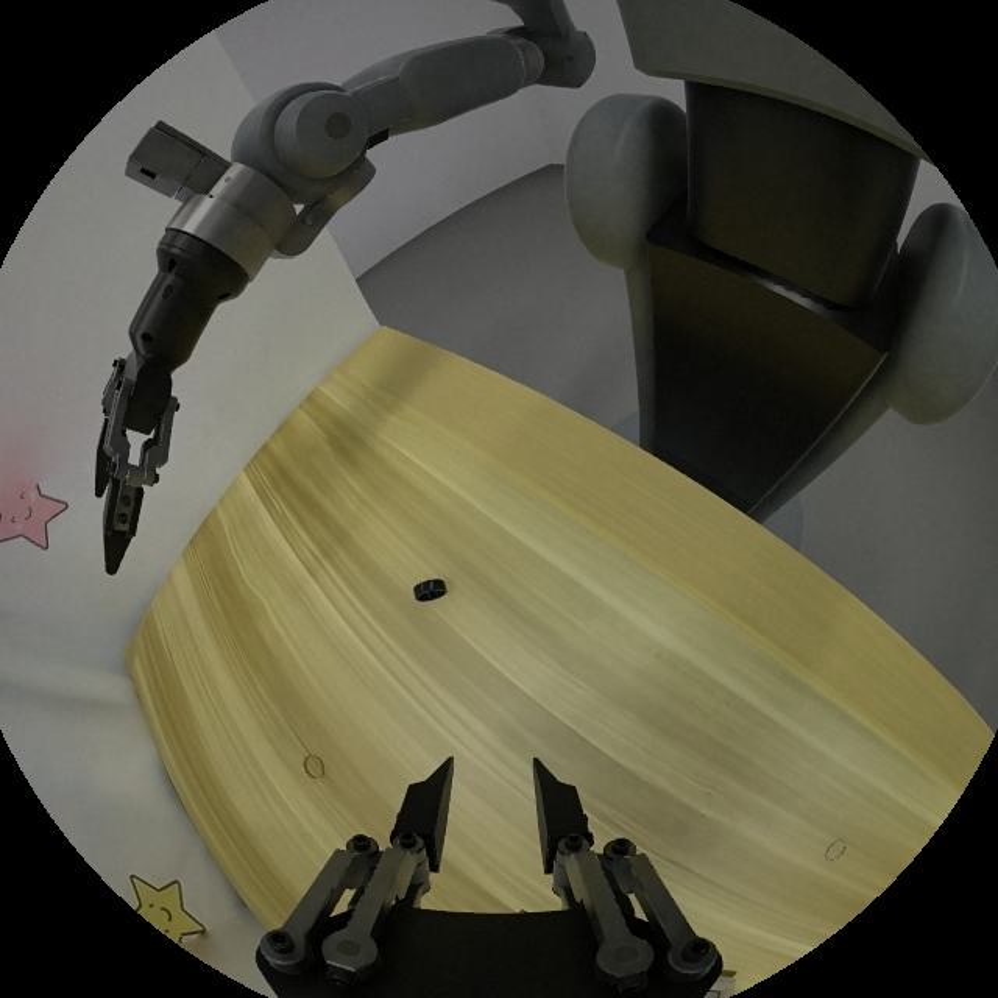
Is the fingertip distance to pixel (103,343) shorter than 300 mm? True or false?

false

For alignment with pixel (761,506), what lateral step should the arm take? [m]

That's 0.316 m to the right.

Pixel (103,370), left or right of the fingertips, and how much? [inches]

Should be 14.6 in to the left.

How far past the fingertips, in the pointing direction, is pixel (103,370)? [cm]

3.6 cm from the fingertips.

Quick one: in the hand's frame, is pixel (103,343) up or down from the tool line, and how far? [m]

Go 0.263 m up.

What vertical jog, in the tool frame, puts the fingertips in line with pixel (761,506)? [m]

It's 0.135 m up in the gripper's frame.

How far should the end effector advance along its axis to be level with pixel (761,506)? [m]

Pixel (761,506) is 0.226 m ahead.

